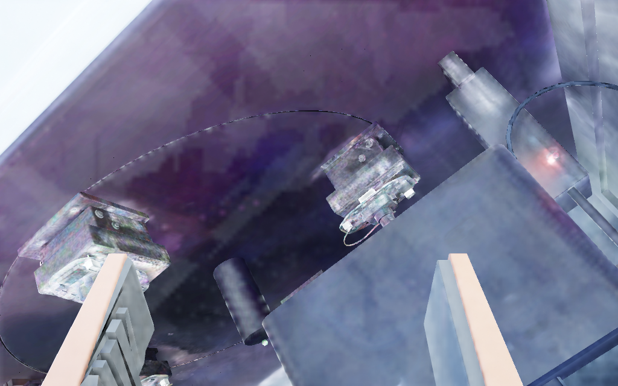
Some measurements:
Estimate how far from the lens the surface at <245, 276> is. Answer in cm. Approximately 46.8 cm.
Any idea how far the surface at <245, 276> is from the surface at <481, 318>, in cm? Approximately 36.6 cm.
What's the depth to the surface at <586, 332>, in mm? Approximately 257 mm.
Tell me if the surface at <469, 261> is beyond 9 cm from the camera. Yes.
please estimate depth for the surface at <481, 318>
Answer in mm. Approximately 116 mm.
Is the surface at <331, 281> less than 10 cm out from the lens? No.
